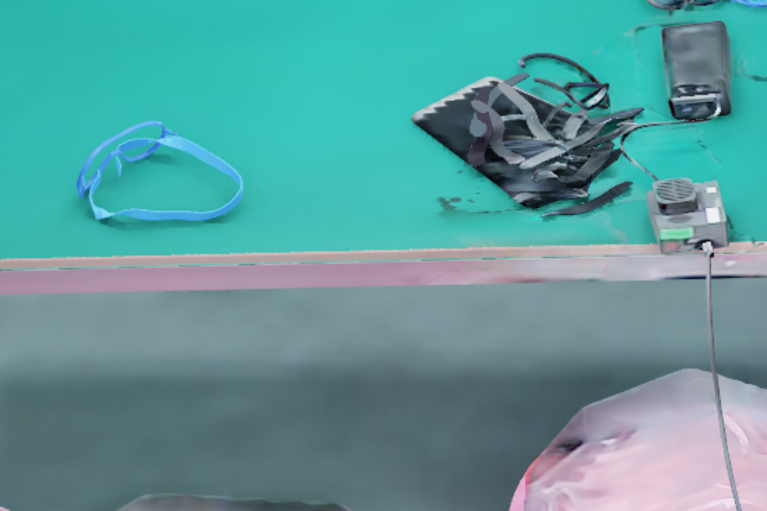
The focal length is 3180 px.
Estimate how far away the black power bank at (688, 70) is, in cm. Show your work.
Real span ≈ 7.2 cm
Edges: (665, 73), (730, 67)
Apparent span = √((730 - 665)² + (73 - 67)²) = 65 px
Distance from the camera = focal length × real span / apparent span = 3180 × 7.2 / 65 = 352.2 cm
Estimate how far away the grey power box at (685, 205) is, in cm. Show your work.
Real span ≈ 8.0 cm
Edges: (682, 177), (691, 251)
Apparent span = √((691 - 682)² + (251 - 177)²) = 75 px
Distance from the camera = focal length × real span / apparent span = 3180 × 8.0 / 75 = 339.2 cm
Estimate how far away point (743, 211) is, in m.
3.249
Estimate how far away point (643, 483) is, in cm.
359.4
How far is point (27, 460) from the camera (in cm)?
417.8
